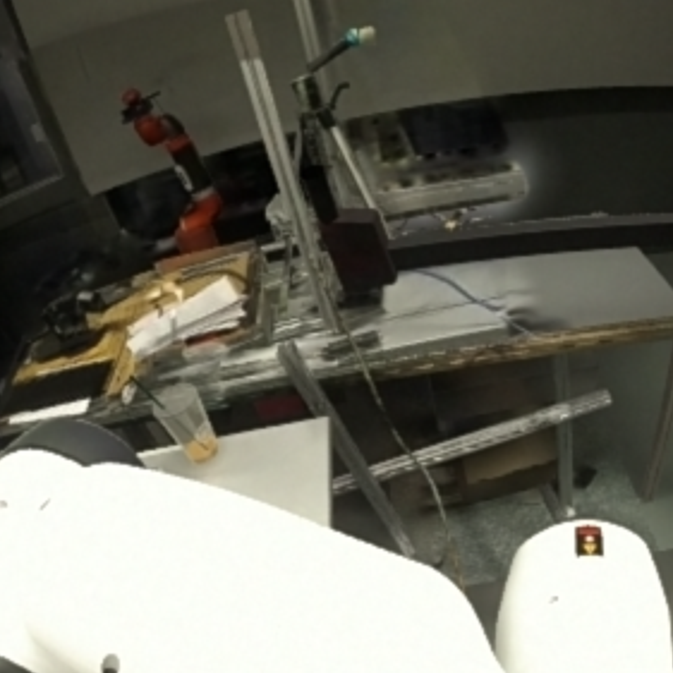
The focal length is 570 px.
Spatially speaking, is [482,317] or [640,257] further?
[640,257]

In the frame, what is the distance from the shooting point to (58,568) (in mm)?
181

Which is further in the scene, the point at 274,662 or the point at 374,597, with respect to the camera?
the point at 374,597

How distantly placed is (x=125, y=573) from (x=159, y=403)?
91.1 cm

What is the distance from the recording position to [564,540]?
29.9 cm

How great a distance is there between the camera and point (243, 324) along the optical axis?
4.404 ft

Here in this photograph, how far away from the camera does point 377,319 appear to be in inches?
54.80

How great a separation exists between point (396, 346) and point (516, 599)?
3.320ft

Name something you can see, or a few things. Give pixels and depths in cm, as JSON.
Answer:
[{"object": "plastic cup", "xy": [195, 444], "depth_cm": 108.7}]

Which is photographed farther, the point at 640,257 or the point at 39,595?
the point at 640,257

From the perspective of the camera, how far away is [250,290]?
1461 millimetres

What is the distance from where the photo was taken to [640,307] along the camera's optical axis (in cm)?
123.8

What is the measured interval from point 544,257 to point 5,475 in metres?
1.45

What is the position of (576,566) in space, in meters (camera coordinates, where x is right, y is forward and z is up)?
(0.132, 0.277, -0.123)

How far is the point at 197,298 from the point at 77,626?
53.91 inches

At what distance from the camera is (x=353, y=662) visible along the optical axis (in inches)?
7.29

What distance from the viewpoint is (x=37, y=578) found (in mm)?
181

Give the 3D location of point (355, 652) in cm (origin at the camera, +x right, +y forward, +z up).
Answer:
(0.6, 18.7, -11.5)
